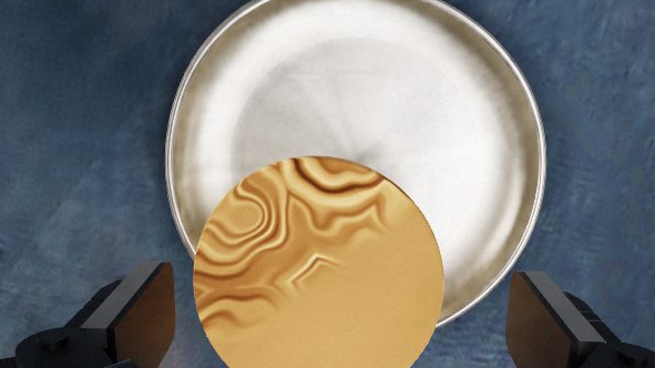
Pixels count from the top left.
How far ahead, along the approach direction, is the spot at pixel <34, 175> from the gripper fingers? 7.2 cm
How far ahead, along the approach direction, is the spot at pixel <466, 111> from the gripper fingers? 7.3 cm
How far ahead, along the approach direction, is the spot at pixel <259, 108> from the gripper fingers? 7.2 cm
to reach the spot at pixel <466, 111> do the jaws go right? yes
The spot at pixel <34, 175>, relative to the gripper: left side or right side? left
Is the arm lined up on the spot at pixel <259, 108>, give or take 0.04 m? no
